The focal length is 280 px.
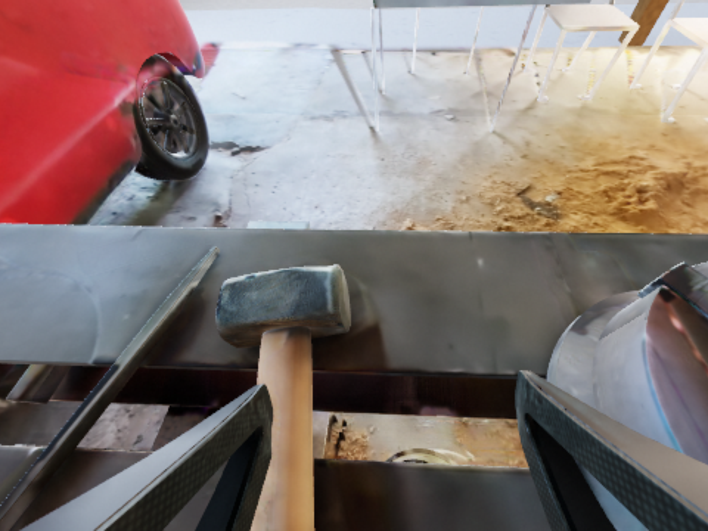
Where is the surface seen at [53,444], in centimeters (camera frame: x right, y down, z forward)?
(-18.8, 11.6, 21.0)

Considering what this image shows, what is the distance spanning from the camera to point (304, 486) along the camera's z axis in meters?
0.16

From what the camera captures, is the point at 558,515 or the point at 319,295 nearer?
the point at 558,515

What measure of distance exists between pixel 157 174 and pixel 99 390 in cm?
169.4

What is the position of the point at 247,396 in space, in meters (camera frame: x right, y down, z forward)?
(-0.030, 0.039, 0.089)

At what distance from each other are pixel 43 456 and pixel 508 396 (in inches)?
18.05

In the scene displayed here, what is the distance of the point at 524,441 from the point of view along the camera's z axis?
7.8 centimetres

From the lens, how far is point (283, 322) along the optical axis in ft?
0.65

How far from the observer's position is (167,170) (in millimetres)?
1600

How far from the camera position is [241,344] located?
0.22 meters

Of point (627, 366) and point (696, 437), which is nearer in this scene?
point (696, 437)

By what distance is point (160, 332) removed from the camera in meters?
0.25

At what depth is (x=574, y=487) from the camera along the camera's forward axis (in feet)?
0.21

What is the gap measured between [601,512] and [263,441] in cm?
9.0

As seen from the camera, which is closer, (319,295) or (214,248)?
(319,295)

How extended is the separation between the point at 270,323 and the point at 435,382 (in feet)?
1.01

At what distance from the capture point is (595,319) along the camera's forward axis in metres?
0.18
